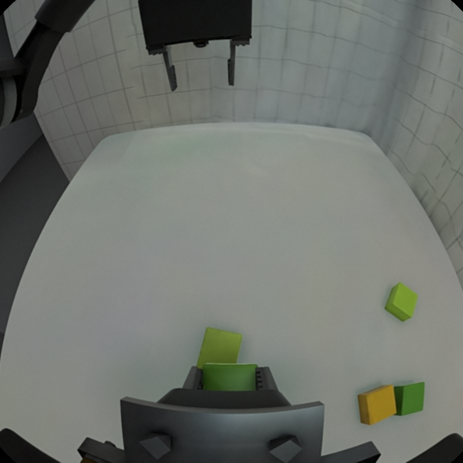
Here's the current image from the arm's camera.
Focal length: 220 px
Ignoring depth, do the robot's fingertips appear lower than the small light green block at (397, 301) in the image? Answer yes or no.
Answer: yes
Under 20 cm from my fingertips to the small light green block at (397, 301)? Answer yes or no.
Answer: yes
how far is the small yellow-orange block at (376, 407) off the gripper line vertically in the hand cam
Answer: 5.8 cm down
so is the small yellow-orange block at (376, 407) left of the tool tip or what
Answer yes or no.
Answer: no
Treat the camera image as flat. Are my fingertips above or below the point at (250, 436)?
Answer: above
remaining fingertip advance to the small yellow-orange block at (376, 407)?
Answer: 1.2 cm
